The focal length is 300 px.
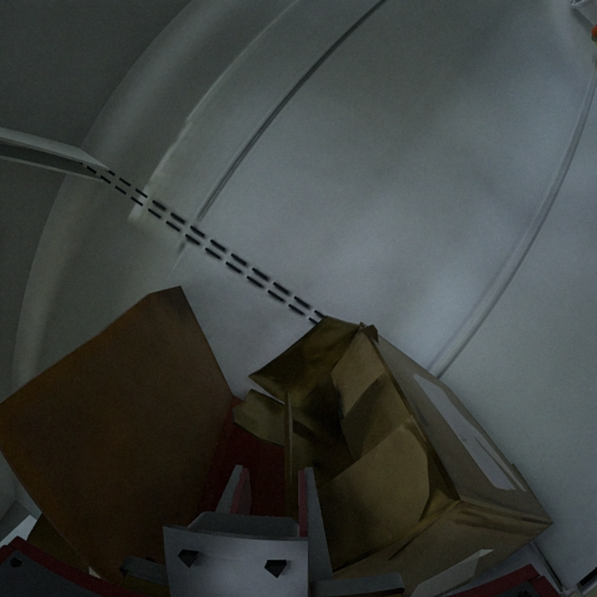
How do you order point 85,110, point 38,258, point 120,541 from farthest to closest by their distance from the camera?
1. point 38,258
2. point 85,110
3. point 120,541

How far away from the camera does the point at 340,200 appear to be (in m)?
0.27

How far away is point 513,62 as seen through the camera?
0.744ft

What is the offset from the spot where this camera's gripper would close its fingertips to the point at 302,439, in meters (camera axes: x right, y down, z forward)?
(0.015, 0.026, 0.106)

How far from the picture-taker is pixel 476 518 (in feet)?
0.27

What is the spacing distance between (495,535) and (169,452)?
0.641 feet

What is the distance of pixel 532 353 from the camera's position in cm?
21.0

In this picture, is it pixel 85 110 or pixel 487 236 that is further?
pixel 487 236

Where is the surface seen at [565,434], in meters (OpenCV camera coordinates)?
(0.195, 0.099, 0.138)

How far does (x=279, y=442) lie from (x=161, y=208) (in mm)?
243

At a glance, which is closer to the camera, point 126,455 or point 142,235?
point 126,455

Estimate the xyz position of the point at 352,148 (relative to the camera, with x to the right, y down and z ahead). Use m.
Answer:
(0.052, -0.145, 0.260)

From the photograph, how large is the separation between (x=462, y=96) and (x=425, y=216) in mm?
157

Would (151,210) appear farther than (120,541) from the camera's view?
Yes

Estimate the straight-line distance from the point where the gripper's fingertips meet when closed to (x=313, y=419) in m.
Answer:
0.15

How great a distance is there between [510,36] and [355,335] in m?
0.46

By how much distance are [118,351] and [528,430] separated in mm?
295

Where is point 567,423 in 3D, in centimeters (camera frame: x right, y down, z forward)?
(19.9, 9.2, 14.2)

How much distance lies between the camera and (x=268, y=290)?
29.3 centimetres

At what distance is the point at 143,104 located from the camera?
0.776ft

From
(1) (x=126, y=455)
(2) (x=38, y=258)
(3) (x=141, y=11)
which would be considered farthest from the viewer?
(2) (x=38, y=258)

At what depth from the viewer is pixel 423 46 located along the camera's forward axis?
0.23m

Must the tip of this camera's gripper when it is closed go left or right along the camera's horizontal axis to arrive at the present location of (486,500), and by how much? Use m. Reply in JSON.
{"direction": "right", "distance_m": 0.090}

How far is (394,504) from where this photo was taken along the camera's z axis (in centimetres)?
10.3

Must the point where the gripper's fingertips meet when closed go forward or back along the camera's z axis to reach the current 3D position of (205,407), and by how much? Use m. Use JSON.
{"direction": "forward", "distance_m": 0.108}

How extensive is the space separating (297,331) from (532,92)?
44.0cm

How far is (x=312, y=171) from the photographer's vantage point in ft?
0.87
